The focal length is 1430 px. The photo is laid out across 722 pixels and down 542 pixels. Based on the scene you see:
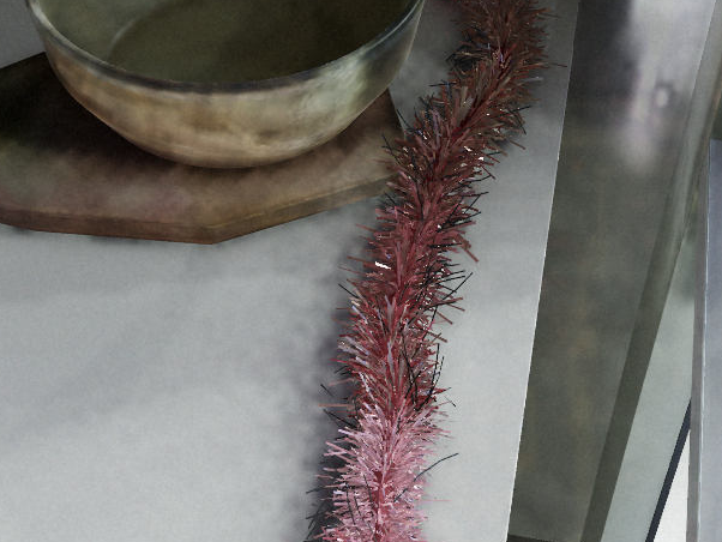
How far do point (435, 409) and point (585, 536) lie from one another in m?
0.848

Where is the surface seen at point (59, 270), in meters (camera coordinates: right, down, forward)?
(-0.236, 0.000, 1.109)

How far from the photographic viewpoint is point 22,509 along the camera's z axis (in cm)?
96.3

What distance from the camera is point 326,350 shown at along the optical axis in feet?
3.484

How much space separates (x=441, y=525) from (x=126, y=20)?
21.87 inches

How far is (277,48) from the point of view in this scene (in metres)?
1.245

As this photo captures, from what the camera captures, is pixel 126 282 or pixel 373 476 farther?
pixel 126 282

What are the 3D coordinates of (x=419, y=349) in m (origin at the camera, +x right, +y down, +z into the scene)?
(0.042, 0.057, 1.036)

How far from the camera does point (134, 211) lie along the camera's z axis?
1122 mm

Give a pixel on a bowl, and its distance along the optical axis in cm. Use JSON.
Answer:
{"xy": [226, 26], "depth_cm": 126.4}

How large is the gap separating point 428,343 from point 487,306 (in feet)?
0.345

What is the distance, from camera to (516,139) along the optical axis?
1220 millimetres

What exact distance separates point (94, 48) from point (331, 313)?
0.331 m

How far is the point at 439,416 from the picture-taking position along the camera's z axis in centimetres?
102.4

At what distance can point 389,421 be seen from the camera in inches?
37.71

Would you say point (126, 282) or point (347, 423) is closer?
point (347, 423)

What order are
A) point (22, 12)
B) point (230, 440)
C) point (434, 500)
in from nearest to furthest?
point (434, 500)
point (230, 440)
point (22, 12)

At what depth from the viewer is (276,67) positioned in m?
1.228
